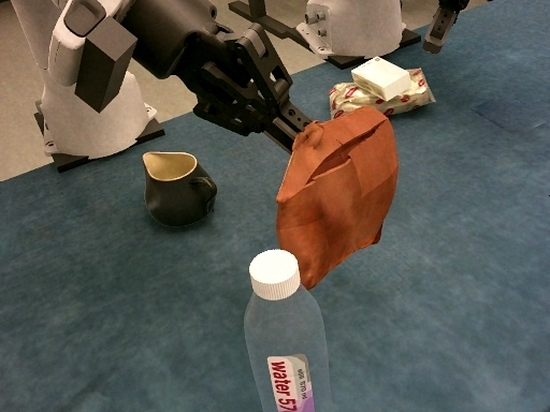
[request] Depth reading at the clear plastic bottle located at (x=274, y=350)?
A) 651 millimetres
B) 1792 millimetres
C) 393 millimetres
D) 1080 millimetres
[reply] C
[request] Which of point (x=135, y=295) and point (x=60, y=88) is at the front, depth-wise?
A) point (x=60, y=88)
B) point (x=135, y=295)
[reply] B
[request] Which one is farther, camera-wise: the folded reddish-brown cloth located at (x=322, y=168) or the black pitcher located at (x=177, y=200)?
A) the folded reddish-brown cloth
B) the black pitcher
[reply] B
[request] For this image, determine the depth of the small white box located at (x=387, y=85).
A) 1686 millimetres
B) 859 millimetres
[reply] B
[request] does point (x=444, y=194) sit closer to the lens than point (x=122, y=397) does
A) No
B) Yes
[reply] A
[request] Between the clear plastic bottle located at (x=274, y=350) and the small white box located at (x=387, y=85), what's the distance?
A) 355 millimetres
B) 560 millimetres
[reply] B
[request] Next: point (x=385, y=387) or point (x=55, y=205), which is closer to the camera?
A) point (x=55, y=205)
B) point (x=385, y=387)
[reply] B
